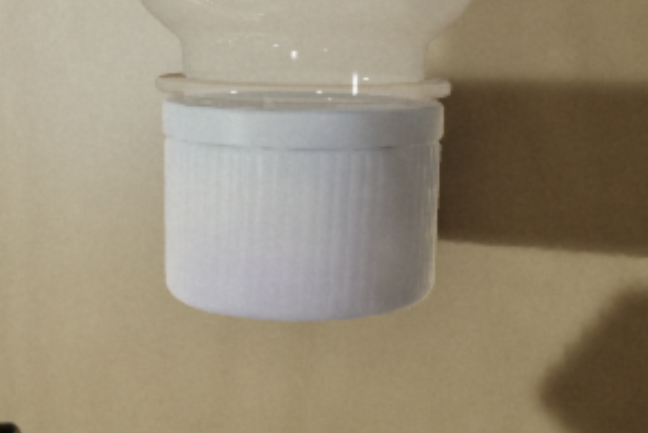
fingertip approach offset of the point at <254, 289> (mm) = 14
the point at <254, 289> lateral side relative to the gripper = left
